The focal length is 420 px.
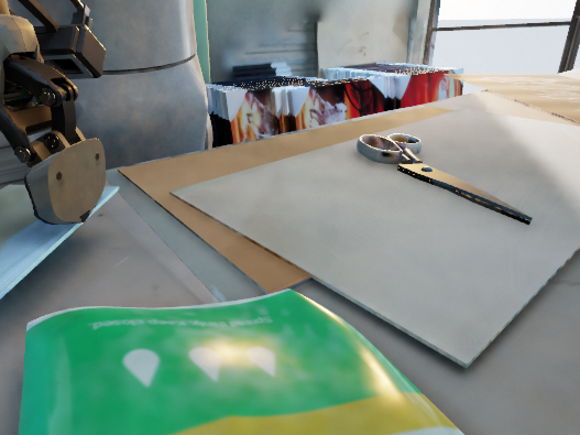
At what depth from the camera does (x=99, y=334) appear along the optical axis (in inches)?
6.41

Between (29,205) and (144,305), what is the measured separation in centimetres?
11.7

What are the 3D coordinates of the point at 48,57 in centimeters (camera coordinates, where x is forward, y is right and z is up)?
(29.3, -17.5, 11.6)

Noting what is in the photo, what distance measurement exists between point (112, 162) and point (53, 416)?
420mm

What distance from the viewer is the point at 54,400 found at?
135mm

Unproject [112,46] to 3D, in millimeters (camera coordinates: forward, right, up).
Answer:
(450, -196, 189)

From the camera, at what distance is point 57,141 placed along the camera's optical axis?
0.723ft

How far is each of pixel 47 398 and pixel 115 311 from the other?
5.0cm

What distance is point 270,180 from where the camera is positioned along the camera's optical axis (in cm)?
39.4

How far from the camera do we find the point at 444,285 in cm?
24.5

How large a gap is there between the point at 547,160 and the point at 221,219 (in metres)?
0.360

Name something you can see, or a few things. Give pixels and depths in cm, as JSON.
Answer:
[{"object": "scissors", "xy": [395, 151], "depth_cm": 43.3}, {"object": "flat board", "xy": [400, 257], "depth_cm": 27.3}]

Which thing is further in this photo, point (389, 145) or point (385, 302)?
point (389, 145)

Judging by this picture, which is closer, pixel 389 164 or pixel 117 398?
pixel 117 398

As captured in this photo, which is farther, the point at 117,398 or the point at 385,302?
the point at 385,302

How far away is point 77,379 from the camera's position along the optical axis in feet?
0.464

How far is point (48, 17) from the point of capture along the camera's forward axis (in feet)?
0.928

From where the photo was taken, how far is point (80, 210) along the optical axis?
0.245m
